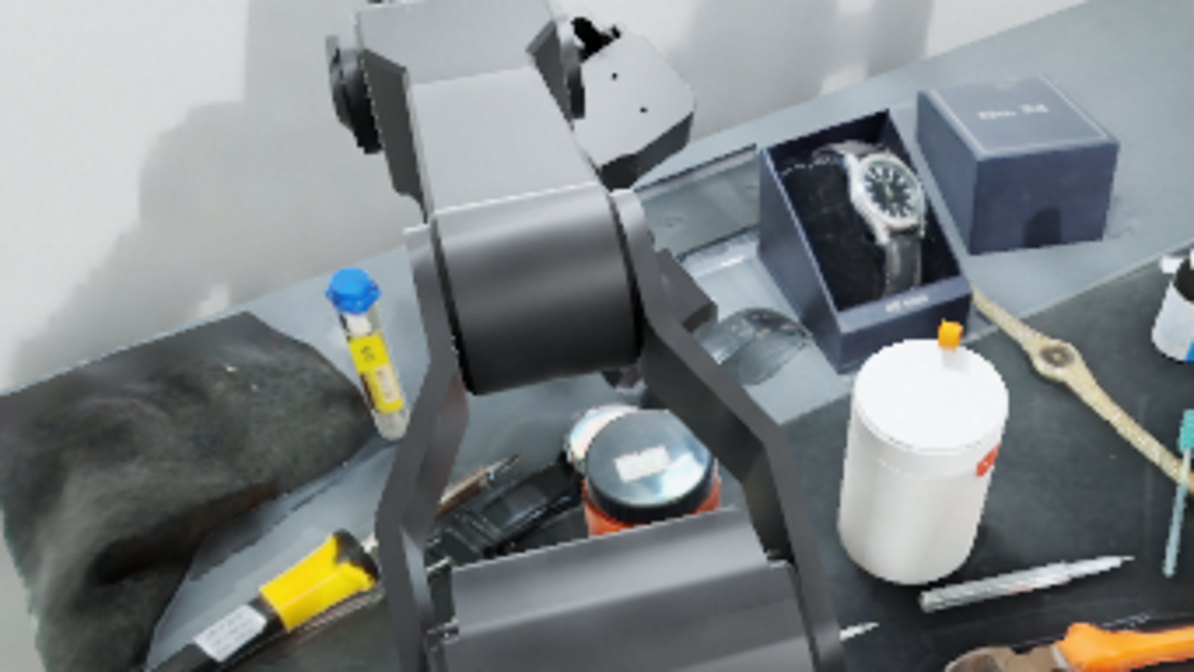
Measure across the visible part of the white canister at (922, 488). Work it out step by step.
Physical size ≈ 6.0 cm
Opposite edges: (844, 478), (983, 497)
Apparent size = √((983 - 844)² + (497 - 478)²) = 140 px
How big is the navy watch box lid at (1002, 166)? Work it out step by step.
Physical size ≈ 11.4 cm
Opposite edges: (931, 176), (1119, 150)
Apparent size = √((1119 - 931)² + (176 - 150)²) = 190 px
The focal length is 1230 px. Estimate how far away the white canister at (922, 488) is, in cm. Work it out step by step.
Depth = focal length · physical size / apparent size = 1230 · 6.0 / 140 = 52.7 cm
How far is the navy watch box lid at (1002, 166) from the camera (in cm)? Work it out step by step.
Depth = focal length · physical size / apparent size = 1230 · 11.4 / 190 = 73.8 cm
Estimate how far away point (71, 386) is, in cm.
60.9
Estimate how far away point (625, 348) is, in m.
0.26
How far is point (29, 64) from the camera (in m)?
0.56
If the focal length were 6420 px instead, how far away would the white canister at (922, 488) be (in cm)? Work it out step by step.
Depth = focal length · physical size / apparent size = 6420 · 6.0 / 140 = 275.1 cm
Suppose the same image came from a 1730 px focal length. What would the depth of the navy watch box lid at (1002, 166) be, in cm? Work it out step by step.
Depth = focal length · physical size / apparent size = 1730 · 11.4 / 190 = 103.8 cm
